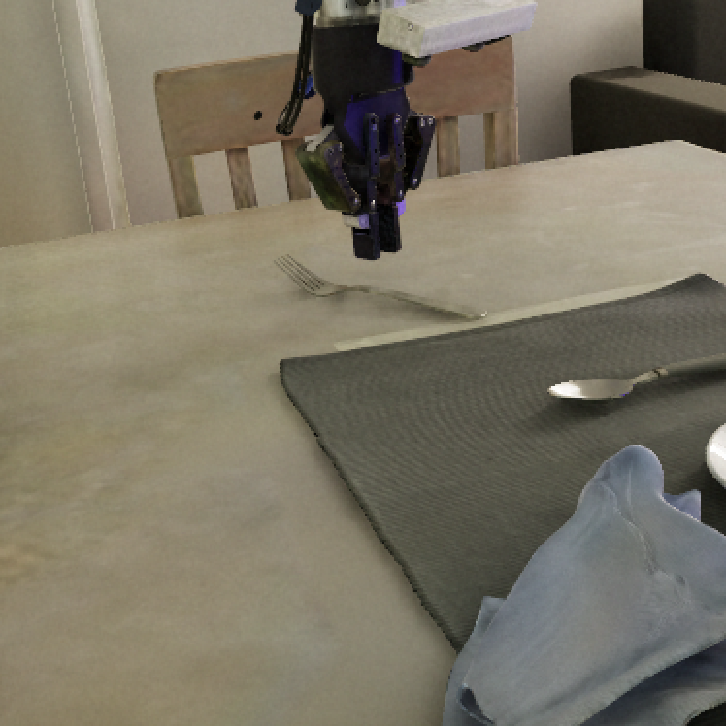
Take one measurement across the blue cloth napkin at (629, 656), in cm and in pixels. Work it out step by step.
Actual span ≈ 8.2 cm
Edge pixels: (527, 564), (696, 716)
Apparent span = sqrt((696 - 527)^2 + (716 - 564)^2) = 227 px
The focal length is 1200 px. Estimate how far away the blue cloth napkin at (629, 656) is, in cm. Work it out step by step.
Depth = focal length * actual span / apparent span = 1200 * 8.2 / 227 = 43.3 cm
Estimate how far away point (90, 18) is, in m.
2.609
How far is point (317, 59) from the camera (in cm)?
86.0
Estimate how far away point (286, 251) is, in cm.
109.9
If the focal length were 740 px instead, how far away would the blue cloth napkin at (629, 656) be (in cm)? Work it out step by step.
Depth = focal length * actual span / apparent span = 740 * 8.2 / 227 = 26.7 cm
